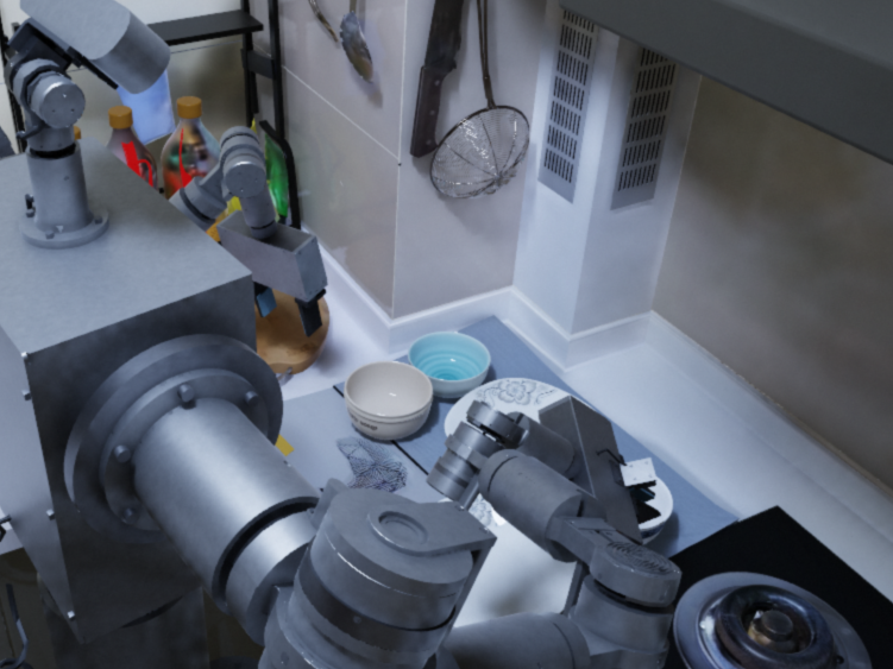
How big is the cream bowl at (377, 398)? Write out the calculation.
True size ~ 12.1 cm
Edge pixels: (344, 400), (432, 400)
Size in pixels = 432 - 344 = 88 px
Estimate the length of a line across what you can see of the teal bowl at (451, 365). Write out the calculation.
True size ~ 9.1 cm
Edge pixels: (428, 377), (476, 339)
Size in pixels = sqrt((476 - 428)**2 + (377 - 339)**2) = 61 px
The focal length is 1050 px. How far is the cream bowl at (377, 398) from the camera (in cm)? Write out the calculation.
Depth = focal length * true size / size in pixels = 1050 * 12.1 / 88 = 144.4 cm
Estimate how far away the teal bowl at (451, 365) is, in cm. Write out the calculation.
Depth = focal length * true size / size in pixels = 1050 * 9.1 / 61 = 156.6 cm
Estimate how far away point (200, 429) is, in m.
0.68
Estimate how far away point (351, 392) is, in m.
1.50
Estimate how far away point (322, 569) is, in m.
0.56
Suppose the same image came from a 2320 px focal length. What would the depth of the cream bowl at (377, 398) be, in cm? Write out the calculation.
Depth = focal length * true size / size in pixels = 2320 * 12.1 / 88 = 319.0 cm
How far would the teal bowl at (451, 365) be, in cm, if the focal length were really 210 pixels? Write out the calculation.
Depth = focal length * true size / size in pixels = 210 * 9.1 / 61 = 31.3 cm
